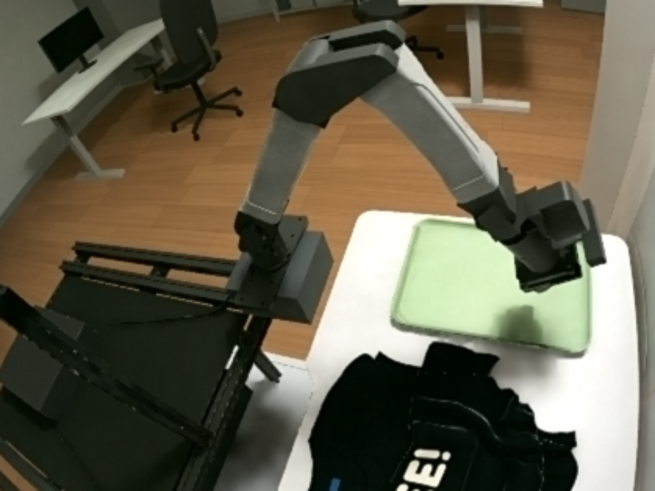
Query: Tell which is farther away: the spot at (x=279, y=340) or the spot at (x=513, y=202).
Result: the spot at (x=279, y=340)
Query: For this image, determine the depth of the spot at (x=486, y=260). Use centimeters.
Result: 77.9 cm
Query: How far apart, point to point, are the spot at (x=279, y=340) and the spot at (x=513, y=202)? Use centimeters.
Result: 134.6 cm
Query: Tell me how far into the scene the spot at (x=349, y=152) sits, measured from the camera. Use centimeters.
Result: 235.6 cm
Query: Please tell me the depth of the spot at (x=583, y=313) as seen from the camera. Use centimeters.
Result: 65.1 cm
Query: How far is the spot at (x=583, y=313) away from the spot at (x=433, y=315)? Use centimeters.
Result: 28.3 cm
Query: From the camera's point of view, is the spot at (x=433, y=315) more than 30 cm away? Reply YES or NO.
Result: YES
